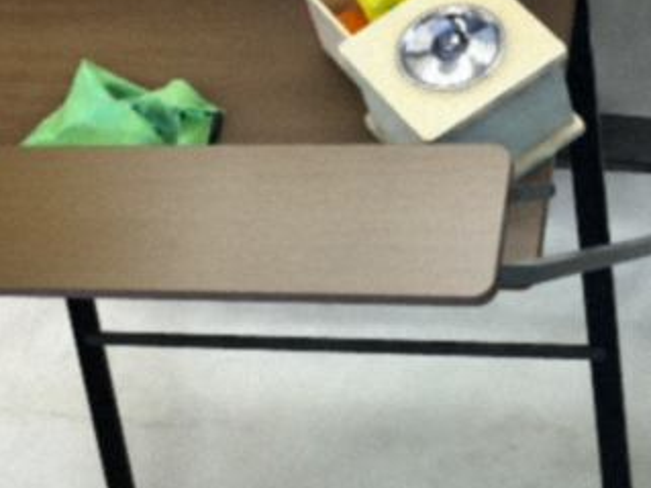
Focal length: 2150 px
the steel pot lid @ column 449, row 33 or the spot at pixel column 480, row 472 farther away: the spot at pixel column 480, row 472
closer to viewer the wooden chest @ column 543, row 119 vs the spot at pixel column 374, row 393: the wooden chest @ column 543, row 119
depth to the spot at pixel column 474, row 131: 1.9m
the spot at pixel column 147, row 248 depth from viewpoint: 1.8m
the spot at pixel column 21, row 362 to the spot at pixel column 354, row 15 depth separation: 0.8m
the spot at pixel column 492, row 119 z-depth: 1.9m
